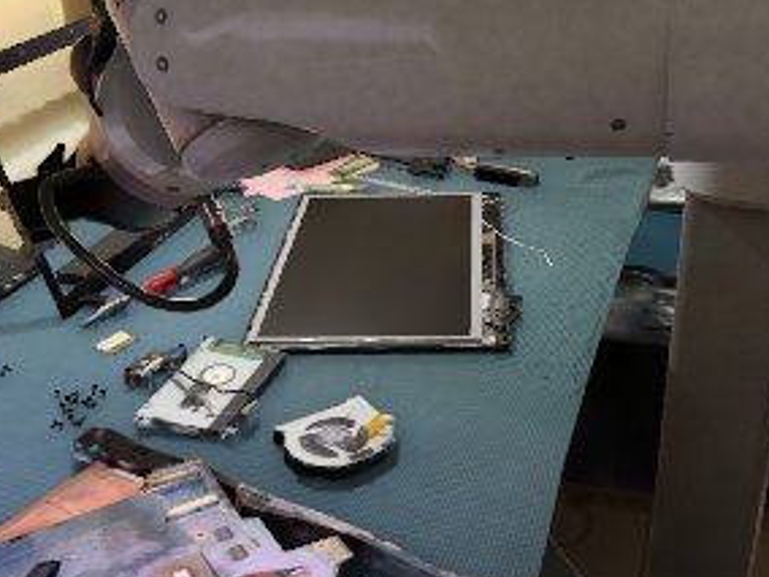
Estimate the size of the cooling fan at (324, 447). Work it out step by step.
True span ~ 8.3 cm
Edge pixels: (284, 463), (394, 421)
Apparent span = sqrt((394 - 284)**2 + (463 - 421)**2) = 118 px
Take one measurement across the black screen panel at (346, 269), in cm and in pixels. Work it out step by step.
True span ~ 19.3 cm
Edge pixels: (273, 271), (481, 267)
Apparent span = sqrt((481 - 273)**2 + (271 - 267)**2) = 208 px
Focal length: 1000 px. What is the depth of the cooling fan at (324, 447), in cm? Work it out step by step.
Depth = focal length * true span / apparent span = 1000 * 8.3 / 118 = 70.3 cm
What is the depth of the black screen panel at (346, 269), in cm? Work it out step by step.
Depth = focal length * true span / apparent span = 1000 * 19.3 / 208 = 92.8 cm
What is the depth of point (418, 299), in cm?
86.9
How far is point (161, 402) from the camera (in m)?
0.738
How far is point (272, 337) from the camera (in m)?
0.819
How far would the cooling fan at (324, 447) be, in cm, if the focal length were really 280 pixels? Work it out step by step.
Depth = focal length * true span / apparent span = 280 * 8.3 / 118 = 19.7 cm
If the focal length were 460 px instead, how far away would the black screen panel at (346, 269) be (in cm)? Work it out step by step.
Depth = focal length * true span / apparent span = 460 * 19.3 / 208 = 42.7 cm
